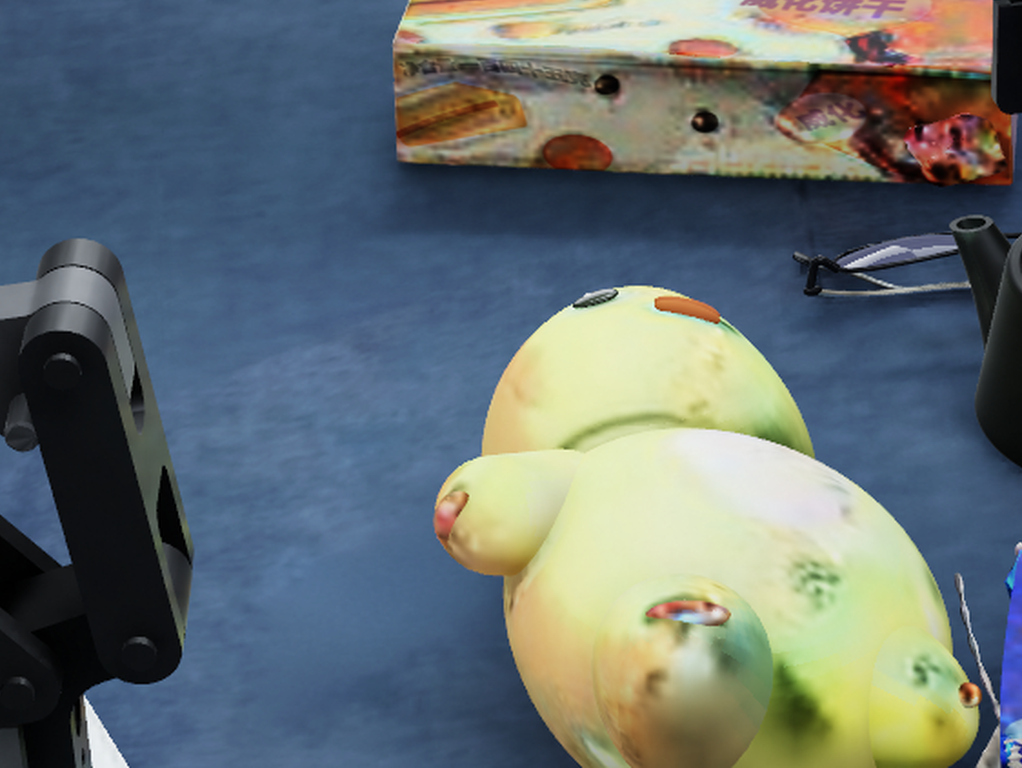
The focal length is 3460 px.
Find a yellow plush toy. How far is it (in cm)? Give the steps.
Location: (681, 543)
Edge pixels: (539, 713), (838, 471)
Apparent size = √((838 − 539)² + (713 − 471)²) = 385 px
Physical size ≈ 10.5 cm
Distance = focal length × physical size ÷ apparent size = 3460 × 10.5 ÷ 385 = 94.4 cm
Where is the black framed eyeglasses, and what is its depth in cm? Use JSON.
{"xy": [873, 261], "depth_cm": 117.0}
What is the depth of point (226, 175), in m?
1.28
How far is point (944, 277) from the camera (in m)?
1.19
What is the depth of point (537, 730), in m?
1.01
